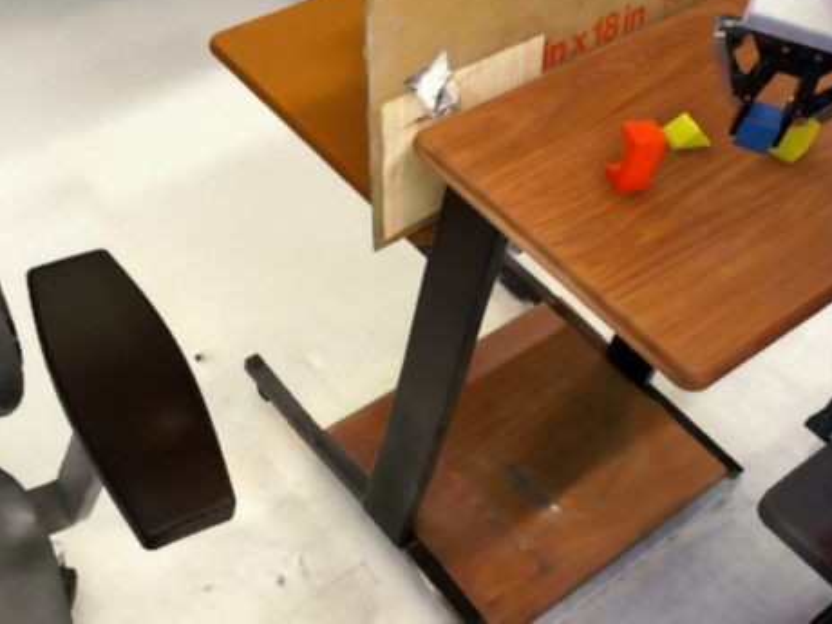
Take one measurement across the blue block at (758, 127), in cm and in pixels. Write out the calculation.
Physical size ~ 4.2 cm
Endpoints: (747, 150), (770, 105)
Apparent size = sqrt((770 - 747)**2 + (150 - 105)**2) = 51 px
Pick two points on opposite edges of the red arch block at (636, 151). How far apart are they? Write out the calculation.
Physical size ~ 6.8 cm
Endpoints: (621, 191), (650, 119)
Apparent size = sqrt((650 - 621)**2 + (191 - 119)**2) = 78 px
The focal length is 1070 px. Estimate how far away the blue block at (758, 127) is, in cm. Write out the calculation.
Distance = focal length * physical size / apparent size = 1070 * 4.2 / 51 = 88.1 cm
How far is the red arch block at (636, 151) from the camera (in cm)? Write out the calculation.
Distance = focal length * physical size / apparent size = 1070 * 6.8 / 78 = 93.3 cm
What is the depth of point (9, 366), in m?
0.92
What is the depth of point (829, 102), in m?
0.88
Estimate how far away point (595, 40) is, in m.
1.15
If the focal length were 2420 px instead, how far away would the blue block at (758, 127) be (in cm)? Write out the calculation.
Distance = focal length * physical size / apparent size = 2420 * 4.2 / 51 = 199.3 cm
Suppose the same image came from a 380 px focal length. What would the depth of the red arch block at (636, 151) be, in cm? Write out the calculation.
Distance = focal length * physical size / apparent size = 380 * 6.8 / 78 = 33.1 cm
